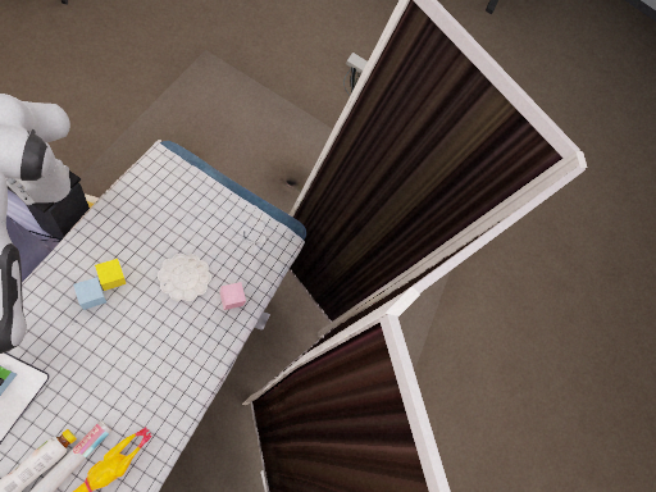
Q: What is the depth value of the yellow cube at (112, 279) in metres? Round it.
A: 1.4
Q: depth of the white bottle at (37, 467)
Measure in metres. Round it.
A: 1.2
Q: How far is it from the plastic food wrap roll at (89, 441) over to the yellow cube at (112, 279) in metres? Round it.
A: 0.5
Q: Let me know the depth of the table at (233, 186). Measure in metres. Round it.
A: 1.7
Q: Range to the plastic food wrap roll at (89, 441) in metres? Round it.
A: 1.2
Q: The white paint palette at (187, 279) or the folding screen at (419, 201), which one's closer?
A: folding screen
Q: Give me the range from the camera to the spot at pixel (124, 484). Measure in metres. Round it.
A: 1.3
Q: Is the spot at pixel (235, 236) further away from the camera than the rubber chicken at (114, 469)? Write 1 for yes and 0 for no.
A: 1
